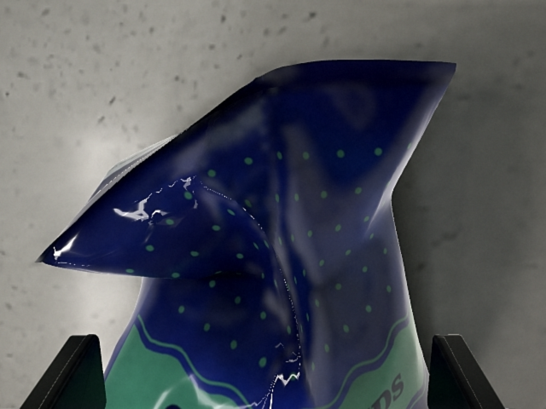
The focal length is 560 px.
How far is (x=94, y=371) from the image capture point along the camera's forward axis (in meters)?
0.14

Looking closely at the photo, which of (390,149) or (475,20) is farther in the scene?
(475,20)

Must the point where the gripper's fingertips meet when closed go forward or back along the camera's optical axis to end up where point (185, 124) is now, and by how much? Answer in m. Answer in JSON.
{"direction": "forward", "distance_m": 0.054}

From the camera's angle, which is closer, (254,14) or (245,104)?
(245,104)

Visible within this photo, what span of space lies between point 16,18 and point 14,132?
0.04 metres

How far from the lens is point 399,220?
0.21 meters

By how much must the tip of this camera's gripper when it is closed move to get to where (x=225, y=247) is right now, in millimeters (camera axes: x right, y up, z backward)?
(-12, 26, -5)

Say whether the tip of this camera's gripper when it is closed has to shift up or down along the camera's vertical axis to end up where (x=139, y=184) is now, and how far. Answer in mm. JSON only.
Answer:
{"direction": "up", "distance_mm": 44}

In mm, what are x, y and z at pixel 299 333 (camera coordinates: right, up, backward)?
(7, -34, -146)

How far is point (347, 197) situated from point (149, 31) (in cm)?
10.2

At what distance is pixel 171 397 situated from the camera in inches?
6.53

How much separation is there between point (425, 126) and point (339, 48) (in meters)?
0.05

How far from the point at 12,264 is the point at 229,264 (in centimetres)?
10.0

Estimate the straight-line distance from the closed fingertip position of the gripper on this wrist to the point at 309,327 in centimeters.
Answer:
1.3

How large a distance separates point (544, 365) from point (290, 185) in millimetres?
133

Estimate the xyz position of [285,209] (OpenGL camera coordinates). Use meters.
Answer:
(0.003, -0.001, -0.154)

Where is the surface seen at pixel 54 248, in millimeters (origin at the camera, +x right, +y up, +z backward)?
(-63, -13, -162)

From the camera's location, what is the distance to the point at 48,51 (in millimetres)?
212

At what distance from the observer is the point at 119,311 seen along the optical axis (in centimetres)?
21.7

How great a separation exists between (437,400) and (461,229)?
3.53 inches

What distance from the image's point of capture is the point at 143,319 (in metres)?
0.18

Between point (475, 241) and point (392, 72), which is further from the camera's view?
point (475, 241)

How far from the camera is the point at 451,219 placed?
21.2 centimetres

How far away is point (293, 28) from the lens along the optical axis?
0.21m

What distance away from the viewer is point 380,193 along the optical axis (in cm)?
17.3
